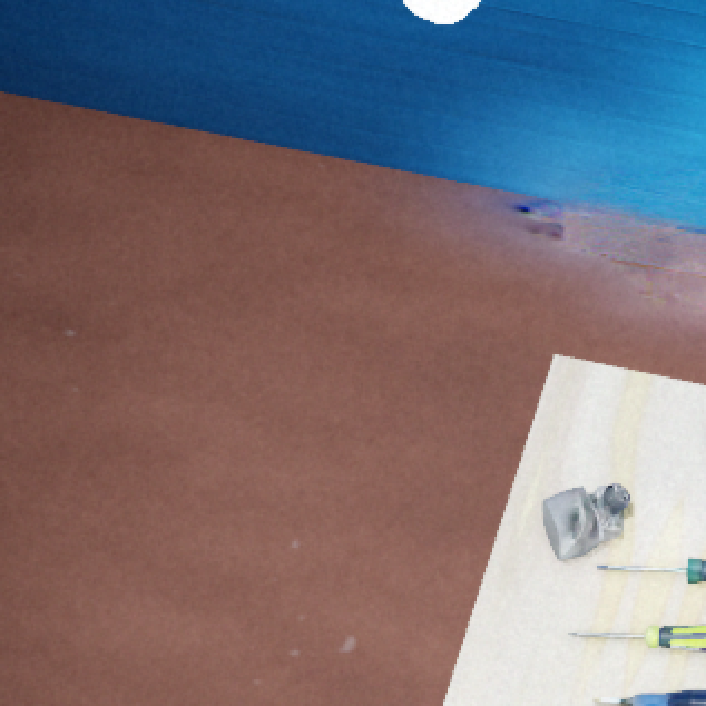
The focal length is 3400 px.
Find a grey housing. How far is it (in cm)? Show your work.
Pixel: (573, 515)
Edges: (545, 532), (627, 505)
Size in pixels = sqrt((627 - 545)^2 + (532 - 505)^2) = 86 px
Actual size: about 10.6 cm
Distance = focal length * actual size / size in pixels = 3400 * 10.6 / 86 = 419.1 cm
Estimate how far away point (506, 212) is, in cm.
498.6
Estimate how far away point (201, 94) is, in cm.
497.5
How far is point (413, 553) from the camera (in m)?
4.710
